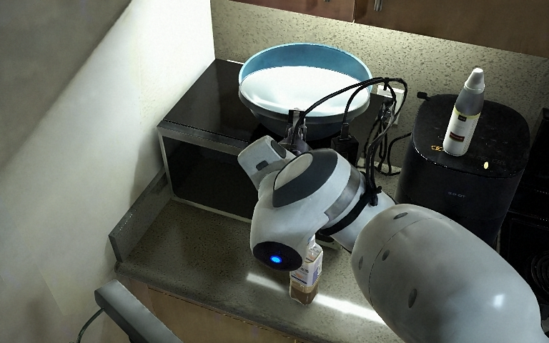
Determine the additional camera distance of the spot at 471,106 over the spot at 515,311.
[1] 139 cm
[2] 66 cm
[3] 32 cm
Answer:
[2] 66 cm
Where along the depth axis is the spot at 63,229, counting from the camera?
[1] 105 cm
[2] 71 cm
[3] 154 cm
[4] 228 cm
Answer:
[1] 105 cm
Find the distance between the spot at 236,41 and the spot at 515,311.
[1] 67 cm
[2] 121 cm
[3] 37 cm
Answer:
[2] 121 cm
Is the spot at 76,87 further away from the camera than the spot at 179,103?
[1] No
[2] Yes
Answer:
[1] No
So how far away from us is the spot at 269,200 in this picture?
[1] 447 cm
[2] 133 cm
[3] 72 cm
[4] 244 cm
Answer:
[3] 72 cm
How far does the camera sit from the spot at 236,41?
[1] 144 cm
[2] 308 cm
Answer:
[1] 144 cm
